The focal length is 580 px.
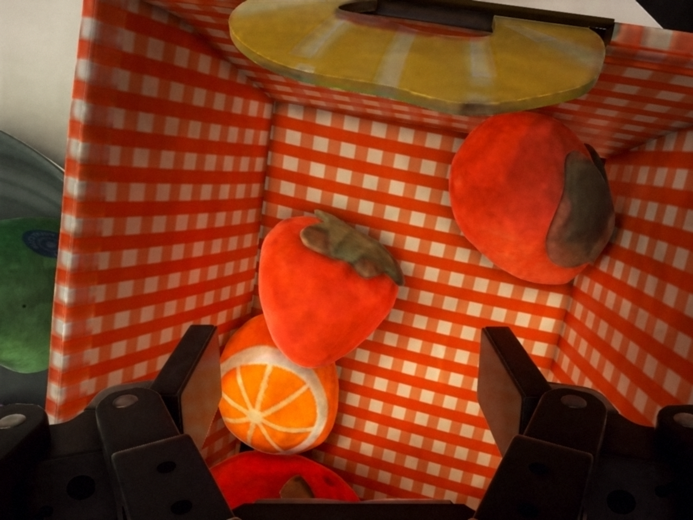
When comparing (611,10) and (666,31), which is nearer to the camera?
(666,31)

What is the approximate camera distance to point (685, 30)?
2.856 feet

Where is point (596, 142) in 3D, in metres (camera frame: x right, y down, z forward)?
(0.084, -0.040, 0.196)

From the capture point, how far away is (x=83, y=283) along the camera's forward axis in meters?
0.173

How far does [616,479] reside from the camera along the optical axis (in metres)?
0.101

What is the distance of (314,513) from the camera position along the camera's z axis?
81 millimetres

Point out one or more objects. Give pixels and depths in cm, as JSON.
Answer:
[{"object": "plush strawberry", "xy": [302, 282], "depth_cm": 18.8}]

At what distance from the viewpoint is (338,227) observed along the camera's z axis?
0.215 metres

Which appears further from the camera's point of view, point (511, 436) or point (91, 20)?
point (91, 20)

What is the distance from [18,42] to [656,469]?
0.983 feet

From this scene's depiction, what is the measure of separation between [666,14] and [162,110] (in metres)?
0.932

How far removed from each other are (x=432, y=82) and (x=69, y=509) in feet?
0.329

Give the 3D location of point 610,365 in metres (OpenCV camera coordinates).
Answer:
(0.085, 0.034, 0.186)

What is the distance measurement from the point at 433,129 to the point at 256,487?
0.150 meters

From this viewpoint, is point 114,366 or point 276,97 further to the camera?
point 276,97

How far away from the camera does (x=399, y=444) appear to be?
0.833 feet

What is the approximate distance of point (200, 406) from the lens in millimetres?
131

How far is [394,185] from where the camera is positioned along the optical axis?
0.758 ft
